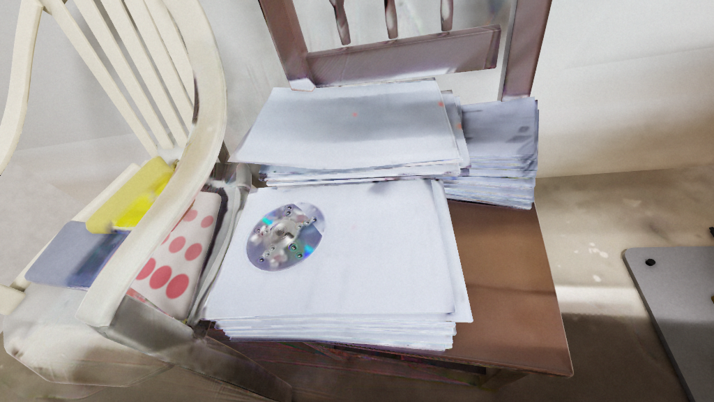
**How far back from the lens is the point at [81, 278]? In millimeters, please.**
518

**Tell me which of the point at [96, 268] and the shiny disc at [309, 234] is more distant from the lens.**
point at [96, 268]

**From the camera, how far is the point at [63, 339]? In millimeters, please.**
504

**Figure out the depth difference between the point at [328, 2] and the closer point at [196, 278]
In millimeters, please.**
93

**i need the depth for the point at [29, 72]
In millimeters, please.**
588

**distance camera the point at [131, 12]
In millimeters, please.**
537

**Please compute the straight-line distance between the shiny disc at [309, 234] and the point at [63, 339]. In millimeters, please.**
497

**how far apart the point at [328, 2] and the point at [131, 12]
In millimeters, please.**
373

